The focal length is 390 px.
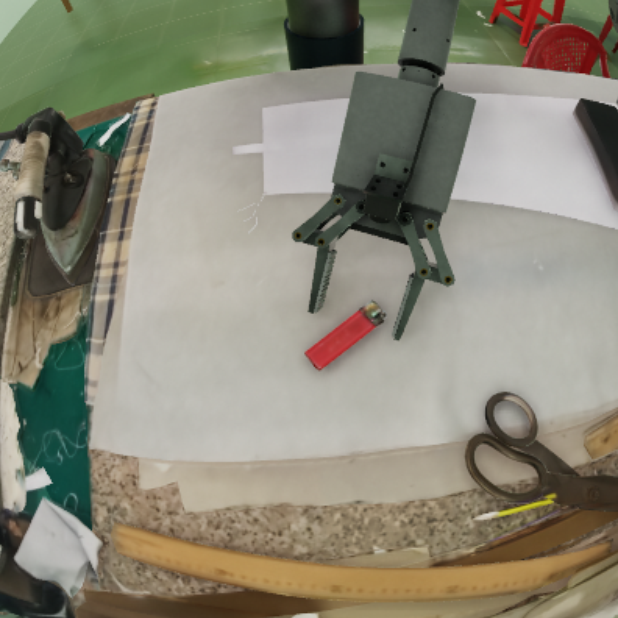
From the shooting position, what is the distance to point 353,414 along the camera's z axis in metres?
0.339

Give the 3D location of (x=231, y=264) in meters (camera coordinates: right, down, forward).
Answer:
(-0.080, -0.046, 0.400)

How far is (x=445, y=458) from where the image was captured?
321mm

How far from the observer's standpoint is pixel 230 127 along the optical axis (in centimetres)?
47.3

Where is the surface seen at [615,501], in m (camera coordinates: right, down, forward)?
(0.297, 0.193, 0.271)

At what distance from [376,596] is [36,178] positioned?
55.6 cm

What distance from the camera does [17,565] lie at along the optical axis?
0.305 m

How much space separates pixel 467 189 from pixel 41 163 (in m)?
0.508

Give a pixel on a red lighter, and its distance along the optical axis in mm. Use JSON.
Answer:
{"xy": [373, 320], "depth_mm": 356}

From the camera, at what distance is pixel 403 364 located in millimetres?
350

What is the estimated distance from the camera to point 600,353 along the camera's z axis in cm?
33.1

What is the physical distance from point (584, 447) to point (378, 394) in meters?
0.220

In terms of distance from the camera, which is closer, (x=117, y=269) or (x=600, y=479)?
(x=600, y=479)

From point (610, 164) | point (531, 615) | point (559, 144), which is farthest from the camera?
point (559, 144)

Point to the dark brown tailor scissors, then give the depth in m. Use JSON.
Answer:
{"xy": [589, 487], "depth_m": 0.278}

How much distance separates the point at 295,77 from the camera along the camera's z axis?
1.640 ft

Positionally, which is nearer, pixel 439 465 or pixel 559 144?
pixel 439 465

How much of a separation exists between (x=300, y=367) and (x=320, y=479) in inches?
4.08

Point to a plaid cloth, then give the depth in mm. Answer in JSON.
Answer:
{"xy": [100, 309], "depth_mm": 399}

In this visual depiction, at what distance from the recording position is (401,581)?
277mm
